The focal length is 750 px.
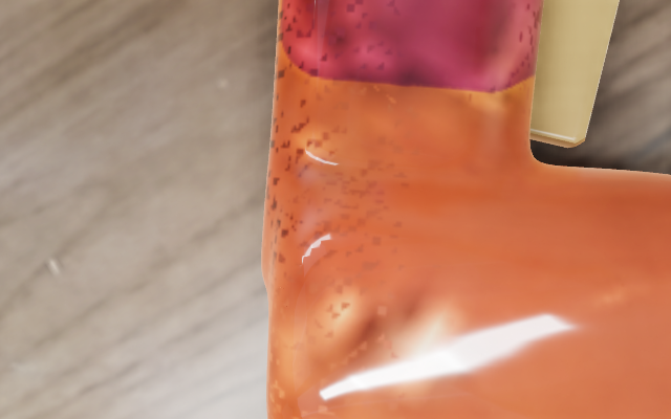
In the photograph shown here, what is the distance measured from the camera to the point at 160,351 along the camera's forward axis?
15.8 cm

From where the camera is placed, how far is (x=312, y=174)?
0.367 ft

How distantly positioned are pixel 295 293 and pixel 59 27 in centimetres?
8.4

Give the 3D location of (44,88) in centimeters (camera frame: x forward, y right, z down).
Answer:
(15.4, -6.0, -2.5)

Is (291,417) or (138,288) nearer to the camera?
(291,417)

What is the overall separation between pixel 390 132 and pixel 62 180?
0.258 feet

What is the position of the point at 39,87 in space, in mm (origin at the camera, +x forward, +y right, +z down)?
(154, -61, -25)

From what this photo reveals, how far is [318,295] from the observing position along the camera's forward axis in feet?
0.342

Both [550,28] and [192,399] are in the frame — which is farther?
[192,399]

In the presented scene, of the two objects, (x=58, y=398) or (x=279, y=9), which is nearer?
(x=279, y=9)

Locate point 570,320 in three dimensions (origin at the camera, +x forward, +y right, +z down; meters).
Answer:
(0.103, 0.032, 0.015)

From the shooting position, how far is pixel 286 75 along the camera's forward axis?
11.6cm

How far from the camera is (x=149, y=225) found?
0.156 m

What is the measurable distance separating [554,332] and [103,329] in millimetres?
97

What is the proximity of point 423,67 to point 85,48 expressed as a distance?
0.252 ft

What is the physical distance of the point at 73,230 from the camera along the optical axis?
0.157 metres

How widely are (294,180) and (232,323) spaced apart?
5.4 centimetres

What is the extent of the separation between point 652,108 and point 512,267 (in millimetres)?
63

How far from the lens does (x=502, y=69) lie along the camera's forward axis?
0.112 meters

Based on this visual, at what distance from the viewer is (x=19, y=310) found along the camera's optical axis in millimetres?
159

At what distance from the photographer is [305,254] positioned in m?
0.106
